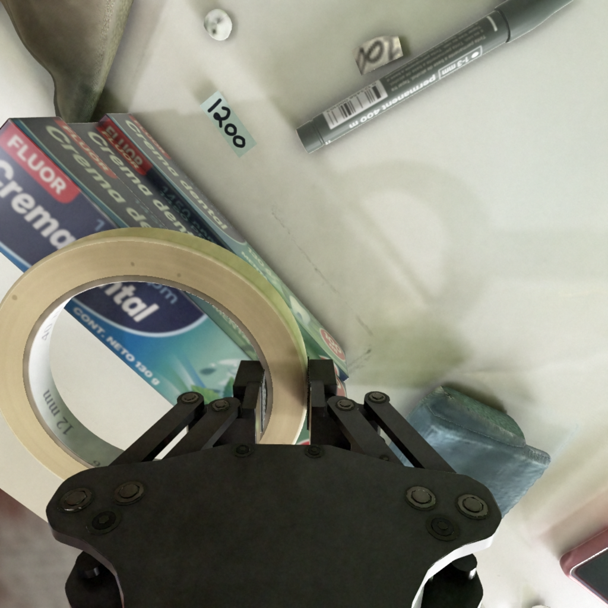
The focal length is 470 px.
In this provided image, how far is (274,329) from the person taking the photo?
145 millimetres

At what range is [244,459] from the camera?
0.105 m

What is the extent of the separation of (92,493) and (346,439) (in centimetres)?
6.7

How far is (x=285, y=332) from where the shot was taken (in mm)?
146

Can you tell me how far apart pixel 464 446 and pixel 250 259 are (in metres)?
0.174

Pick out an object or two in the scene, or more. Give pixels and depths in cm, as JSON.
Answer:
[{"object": "blue green toothpaste box", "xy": [159, 159], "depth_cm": 23.4}, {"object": "small white scrap", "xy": [214, 20], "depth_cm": 22.2}, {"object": "handwritten label", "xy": [372, 57], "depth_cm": 23.0}, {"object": "price label", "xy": [233, 127], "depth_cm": 24.5}, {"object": "cream masking tape roll", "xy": [32, 316], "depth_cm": 14.4}, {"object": "dark grey marker", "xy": [395, 91], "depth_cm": 22.5}]

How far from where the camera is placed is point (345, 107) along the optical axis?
0.751 ft

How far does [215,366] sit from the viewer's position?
7.16 inches

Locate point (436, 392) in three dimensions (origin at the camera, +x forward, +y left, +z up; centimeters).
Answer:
(29.7, -8.4, -5.6)

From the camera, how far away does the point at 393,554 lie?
8.3cm

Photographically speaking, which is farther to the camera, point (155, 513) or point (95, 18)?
point (95, 18)

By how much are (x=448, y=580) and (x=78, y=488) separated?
81mm

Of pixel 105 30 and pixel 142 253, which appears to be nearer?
pixel 142 253

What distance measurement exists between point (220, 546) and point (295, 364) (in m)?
0.072

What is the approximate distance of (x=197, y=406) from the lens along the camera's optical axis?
13.0 cm

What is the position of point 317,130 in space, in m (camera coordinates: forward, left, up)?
(0.233, -0.007, 0.086)

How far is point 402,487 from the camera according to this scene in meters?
0.098

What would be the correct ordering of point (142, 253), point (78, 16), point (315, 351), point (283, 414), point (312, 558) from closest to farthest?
1. point (312, 558)
2. point (142, 253)
3. point (283, 414)
4. point (78, 16)
5. point (315, 351)
